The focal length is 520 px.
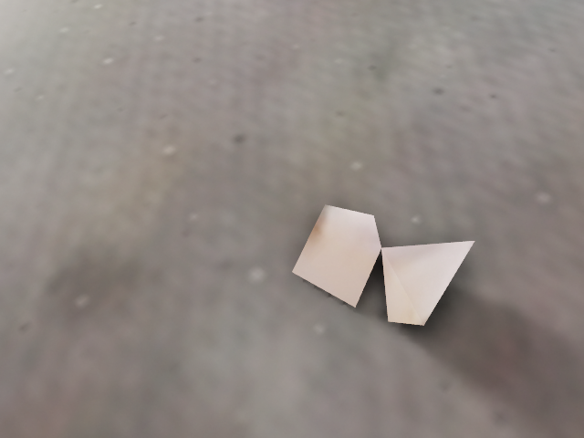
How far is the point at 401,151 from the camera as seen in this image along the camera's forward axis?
0.828ft

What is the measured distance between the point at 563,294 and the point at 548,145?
8.2 cm

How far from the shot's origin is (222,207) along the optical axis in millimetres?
238

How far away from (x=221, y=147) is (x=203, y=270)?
73mm

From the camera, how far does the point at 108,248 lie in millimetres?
228

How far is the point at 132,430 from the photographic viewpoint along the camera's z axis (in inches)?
7.05

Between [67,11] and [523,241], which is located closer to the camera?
[523,241]

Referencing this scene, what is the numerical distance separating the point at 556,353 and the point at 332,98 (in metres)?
0.164

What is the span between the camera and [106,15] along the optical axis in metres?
0.348

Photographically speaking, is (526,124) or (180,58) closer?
(526,124)

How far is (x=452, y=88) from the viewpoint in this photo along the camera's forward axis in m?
0.278

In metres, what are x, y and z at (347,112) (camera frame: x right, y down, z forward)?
(0.029, -0.056, 0.272)

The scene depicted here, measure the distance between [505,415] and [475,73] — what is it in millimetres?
185

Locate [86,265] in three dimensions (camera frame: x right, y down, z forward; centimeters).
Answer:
(-8.8, 2.0, 22.3)

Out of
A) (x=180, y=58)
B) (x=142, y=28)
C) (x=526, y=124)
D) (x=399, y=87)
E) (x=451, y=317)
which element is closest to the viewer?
(x=451, y=317)

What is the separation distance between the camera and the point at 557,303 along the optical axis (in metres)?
0.198

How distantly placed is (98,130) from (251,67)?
0.303 feet

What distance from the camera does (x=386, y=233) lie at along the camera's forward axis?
0.223m

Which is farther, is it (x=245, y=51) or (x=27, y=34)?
(x=27, y=34)

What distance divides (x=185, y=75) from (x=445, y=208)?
0.168 m

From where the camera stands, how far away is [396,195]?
0.235 meters

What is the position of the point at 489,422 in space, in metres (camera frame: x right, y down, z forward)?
(0.066, 0.067, 0.173)

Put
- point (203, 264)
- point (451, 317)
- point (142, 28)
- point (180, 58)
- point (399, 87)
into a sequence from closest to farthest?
point (451, 317) < point (203, 264) < point (399, 87) < point (180, 58) < point (142, 28)
